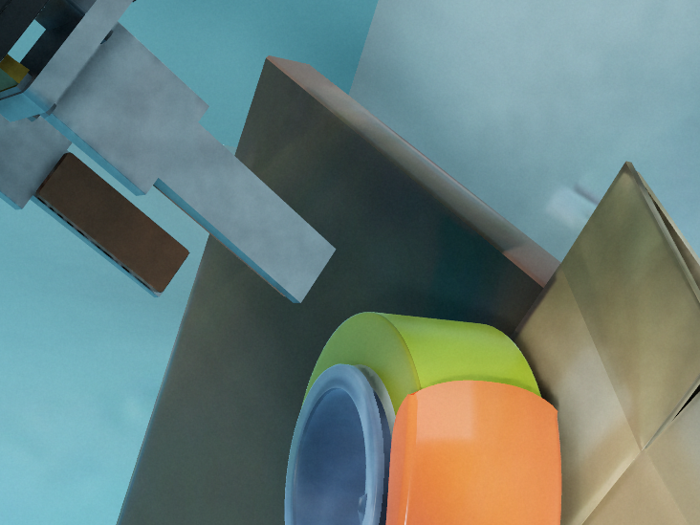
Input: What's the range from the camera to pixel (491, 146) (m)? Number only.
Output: 1.86
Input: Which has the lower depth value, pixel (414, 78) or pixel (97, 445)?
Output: pixel (97, 445)
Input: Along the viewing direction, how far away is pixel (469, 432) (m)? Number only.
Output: 0.44
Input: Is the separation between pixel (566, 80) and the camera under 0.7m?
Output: No.
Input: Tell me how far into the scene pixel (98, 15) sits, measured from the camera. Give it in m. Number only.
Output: 0.29
